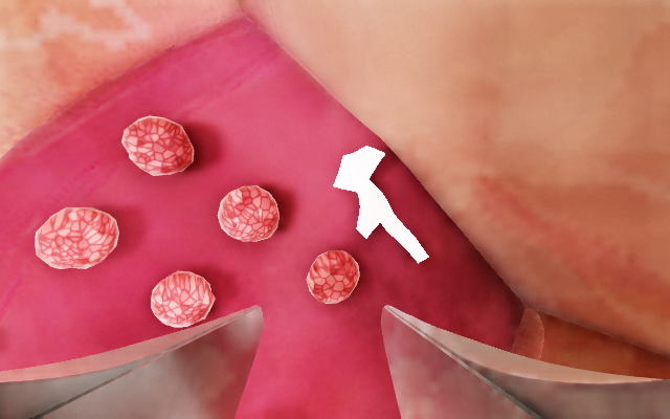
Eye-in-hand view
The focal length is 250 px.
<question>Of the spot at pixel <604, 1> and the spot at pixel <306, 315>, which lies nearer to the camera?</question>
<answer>The spot at pixel <604, 1>.</answer>
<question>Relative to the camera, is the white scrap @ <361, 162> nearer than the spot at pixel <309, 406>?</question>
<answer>Yes.</answer>
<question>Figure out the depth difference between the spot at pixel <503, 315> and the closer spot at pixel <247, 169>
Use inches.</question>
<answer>1 inch.</answer>
